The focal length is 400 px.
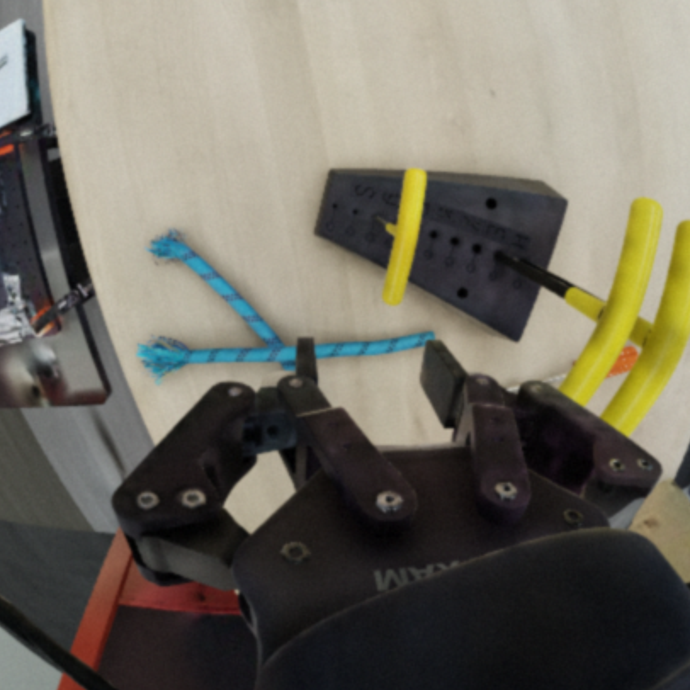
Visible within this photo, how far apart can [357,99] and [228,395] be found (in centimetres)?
27.0

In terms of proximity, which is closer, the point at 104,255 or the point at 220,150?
the point at 220,150

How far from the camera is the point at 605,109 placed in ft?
0.938

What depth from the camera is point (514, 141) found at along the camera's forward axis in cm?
29.7

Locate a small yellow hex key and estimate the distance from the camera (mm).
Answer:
[412,211], 201 mm

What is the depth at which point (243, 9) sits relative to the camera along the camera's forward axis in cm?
22.9

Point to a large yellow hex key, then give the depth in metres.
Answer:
(667, 349), 0.148 metres

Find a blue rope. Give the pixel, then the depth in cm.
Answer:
(174, 357), 33.4 cm

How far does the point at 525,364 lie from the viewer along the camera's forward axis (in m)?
0.395

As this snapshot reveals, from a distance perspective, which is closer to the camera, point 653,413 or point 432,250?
point 432,250

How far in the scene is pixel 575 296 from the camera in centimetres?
19.9

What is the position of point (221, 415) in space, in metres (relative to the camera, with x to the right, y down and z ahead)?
(-0.033, 0.019, 0.101)

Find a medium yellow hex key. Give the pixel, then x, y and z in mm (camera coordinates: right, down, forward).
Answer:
(636, 242), at (145, -46, 154)

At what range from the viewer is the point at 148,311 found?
0.332 metres

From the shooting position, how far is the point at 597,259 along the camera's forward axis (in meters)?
0.352

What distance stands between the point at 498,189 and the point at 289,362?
0.232m

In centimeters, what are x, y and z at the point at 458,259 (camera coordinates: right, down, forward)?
(9.1, -6.7, 30.3)

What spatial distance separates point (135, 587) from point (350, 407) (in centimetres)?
145.1

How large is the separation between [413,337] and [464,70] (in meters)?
0.243

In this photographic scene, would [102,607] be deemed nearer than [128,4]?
No

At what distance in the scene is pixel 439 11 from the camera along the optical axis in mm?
243
